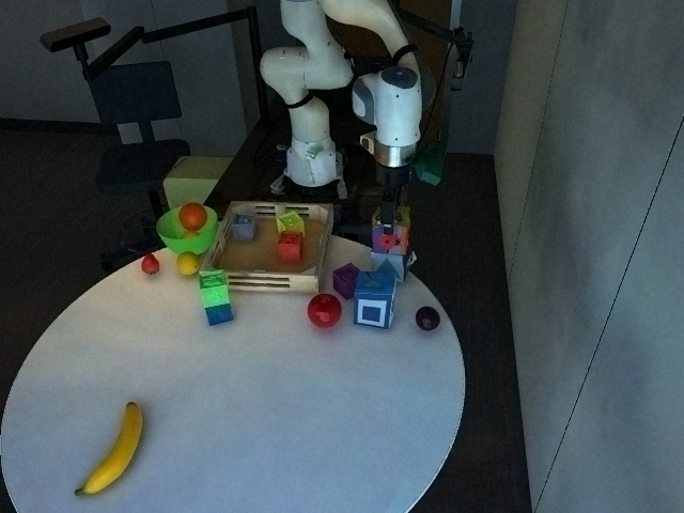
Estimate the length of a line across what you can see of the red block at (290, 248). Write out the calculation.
Actual span: about 7.5 cm
Endpoints: (290, 230), (290, 260)
Apparent span = 260 - 230 = 30 px
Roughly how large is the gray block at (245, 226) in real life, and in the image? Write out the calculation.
Actual span: about 7.5 cm
Endpoints: (245, 212), (245, 241)
Apparent span = 241 - 212 = 29 px
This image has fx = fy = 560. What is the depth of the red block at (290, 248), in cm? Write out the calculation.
Distance from the camera = focal length * actual span / apparent span = 560 * 7.5 / 30 = 140.0 cm
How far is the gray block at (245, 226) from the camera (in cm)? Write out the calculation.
Distance from the camera = focal length * actual span / apparent span = 560 * 7.5 / 29 = 144.8 cm
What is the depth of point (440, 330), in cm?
120.2
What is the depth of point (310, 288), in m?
1.296
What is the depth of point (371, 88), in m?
1.100
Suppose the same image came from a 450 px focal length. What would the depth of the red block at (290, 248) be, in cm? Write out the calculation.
Distance from the camera = focal length * actual span / apparent span = 450 * 7.5 / 30 = 112.5 cm
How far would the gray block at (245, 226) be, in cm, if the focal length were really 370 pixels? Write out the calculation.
Distance from the camera = focal length * actual span / apparent span = 370 * 7.5 / 29 = 95.7 cm
